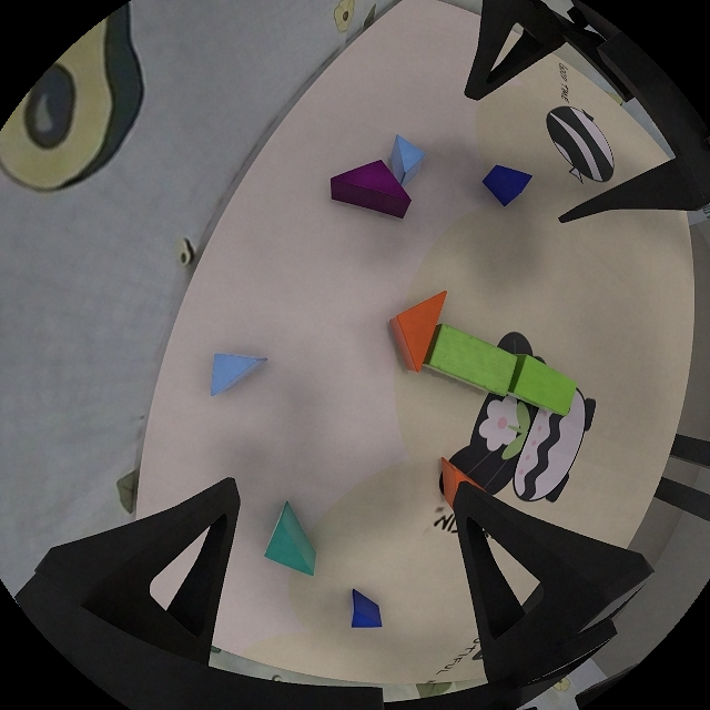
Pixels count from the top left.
<question>What's the distance from my viewpoint to the teal triangular block at (286,549)?</question>
<answer>16.5 centimeters</answer>
<question>From this vantage point, how far off is the dark blue triangular block at (514,180)?</question>
<answer>17.2 centimeters</answer>
<question>Where along the depth axis is the orange triangular block at (423,316), counting from the camera?</question>
<answer>16.9 centimeters</answer>
<question>How much farther from the viewer is the green rectangular block at (545,388) than the spot at (487,569)?</question>
<answer>10.1 centimeters</answer>
